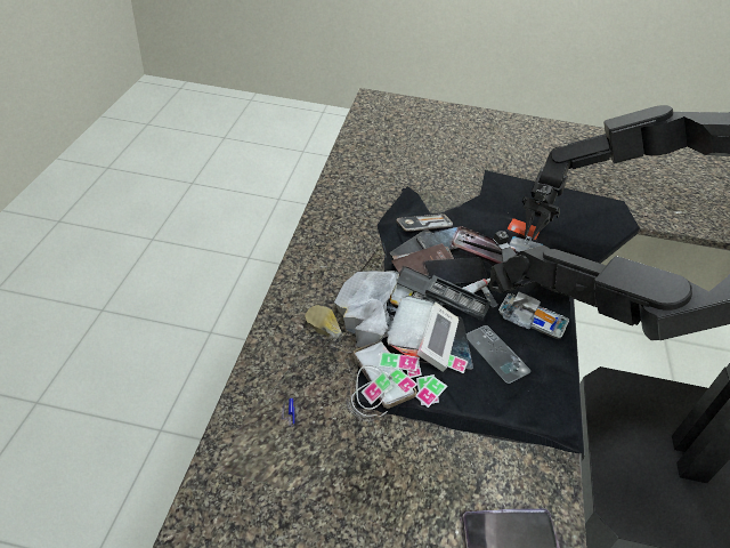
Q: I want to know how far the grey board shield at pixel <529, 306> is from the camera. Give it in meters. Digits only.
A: 1.55
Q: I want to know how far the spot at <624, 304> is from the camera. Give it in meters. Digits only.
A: 1.17
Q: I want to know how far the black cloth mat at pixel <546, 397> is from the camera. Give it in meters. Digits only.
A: 1.36
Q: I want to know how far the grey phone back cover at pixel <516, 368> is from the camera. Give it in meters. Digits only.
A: 1.41
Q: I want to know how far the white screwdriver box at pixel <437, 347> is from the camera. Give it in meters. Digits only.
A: 1.38
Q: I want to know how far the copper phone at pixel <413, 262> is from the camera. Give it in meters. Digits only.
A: 1.62
